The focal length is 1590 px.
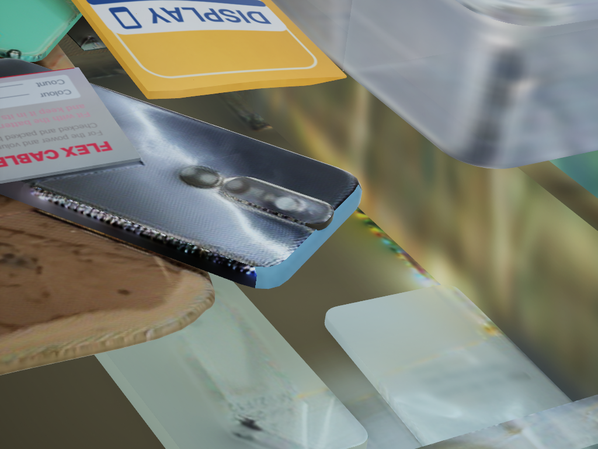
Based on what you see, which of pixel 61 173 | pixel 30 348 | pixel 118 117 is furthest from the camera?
pixel 118 117

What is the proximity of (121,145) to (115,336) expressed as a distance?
9.8 centimetres

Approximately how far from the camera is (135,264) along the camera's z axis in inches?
20.61

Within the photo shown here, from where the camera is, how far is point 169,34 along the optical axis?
2.163 ft

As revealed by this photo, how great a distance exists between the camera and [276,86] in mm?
656

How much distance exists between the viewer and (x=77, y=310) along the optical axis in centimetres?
49.7

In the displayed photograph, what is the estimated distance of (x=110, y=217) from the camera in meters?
0.534

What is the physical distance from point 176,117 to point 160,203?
0.208 feet

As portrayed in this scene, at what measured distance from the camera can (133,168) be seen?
1.838 feet

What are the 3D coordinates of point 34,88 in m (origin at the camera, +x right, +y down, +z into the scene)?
(-0.097, -0.050, 0.584)

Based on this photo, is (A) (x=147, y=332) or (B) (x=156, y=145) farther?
(B) (x=156, y=145)

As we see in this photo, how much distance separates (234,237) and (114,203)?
4.4cm

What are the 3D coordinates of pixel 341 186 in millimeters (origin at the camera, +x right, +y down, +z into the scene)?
(15, -14, 568)

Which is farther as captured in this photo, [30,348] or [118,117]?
[118,117]

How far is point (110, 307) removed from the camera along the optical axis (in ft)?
1.644

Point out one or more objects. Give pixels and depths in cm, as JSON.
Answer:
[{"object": "parts packet", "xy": [56, 102], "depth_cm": 57.9}]

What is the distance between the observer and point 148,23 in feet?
2.167

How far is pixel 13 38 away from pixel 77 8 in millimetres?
45
